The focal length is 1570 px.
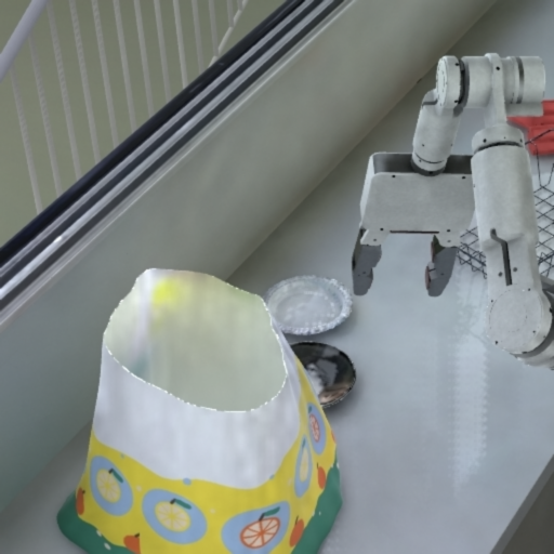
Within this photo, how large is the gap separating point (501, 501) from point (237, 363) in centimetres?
42.9

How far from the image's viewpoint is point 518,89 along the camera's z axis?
6.513ft

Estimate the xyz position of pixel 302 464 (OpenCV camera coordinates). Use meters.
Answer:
(0.034, 0.253, 2.124)

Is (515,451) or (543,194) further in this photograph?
(543,194)

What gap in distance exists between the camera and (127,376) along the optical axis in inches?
79.96

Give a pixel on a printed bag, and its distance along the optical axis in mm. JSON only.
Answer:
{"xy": [235, 414], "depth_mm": 1992}

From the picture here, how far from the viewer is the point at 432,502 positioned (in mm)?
2245

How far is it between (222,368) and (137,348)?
0.527 ft

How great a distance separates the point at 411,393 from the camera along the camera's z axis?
2.427 metres

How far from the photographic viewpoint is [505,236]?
190.6 cm

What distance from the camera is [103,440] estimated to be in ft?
6.918

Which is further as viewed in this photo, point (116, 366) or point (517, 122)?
point (517, 122)

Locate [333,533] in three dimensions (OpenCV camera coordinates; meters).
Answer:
(0.080, 0.361, 2.210)

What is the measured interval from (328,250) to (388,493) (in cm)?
58.8

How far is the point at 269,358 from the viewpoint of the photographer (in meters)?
2.271

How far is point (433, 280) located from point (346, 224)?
1.532 feet

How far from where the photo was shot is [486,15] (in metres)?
3.329

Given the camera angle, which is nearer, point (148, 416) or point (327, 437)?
point (148, 416)

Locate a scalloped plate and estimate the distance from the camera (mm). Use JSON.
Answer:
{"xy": [291, 310], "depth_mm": 2595}
